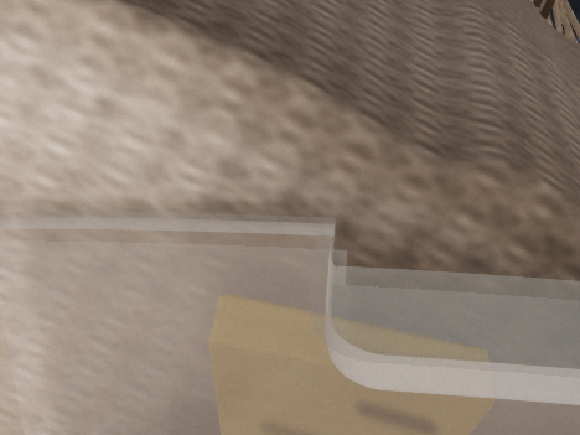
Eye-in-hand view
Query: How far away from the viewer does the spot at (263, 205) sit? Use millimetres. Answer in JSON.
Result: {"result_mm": 164}
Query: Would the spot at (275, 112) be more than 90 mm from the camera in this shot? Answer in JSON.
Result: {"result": true}
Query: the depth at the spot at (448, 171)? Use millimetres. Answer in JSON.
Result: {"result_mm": 162}
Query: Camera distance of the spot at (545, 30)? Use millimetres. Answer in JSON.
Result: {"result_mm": 245}
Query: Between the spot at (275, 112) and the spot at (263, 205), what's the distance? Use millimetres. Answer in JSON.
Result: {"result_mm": 18}
